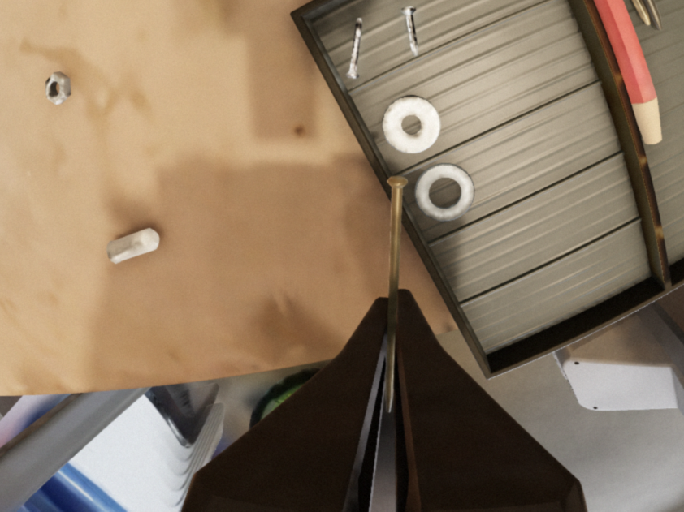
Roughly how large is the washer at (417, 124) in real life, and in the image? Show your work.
Real size ≈ 1.9 cm
Edge pixels: (381, 124), (441, 124)
Size in the image = 441 − 381 = 60 px
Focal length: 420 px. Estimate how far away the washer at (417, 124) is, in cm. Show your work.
Depth = focal length × real size / size in the image = 420 × 1.9 / 60 = 13.3 cm
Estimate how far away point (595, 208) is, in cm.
14.5
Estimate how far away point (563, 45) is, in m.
0.126
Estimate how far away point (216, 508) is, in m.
0.036
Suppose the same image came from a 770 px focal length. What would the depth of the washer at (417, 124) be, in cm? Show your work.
Depth = focal length × real size / size in the image = 770 × 1.9 / 60 = 24.4 cm
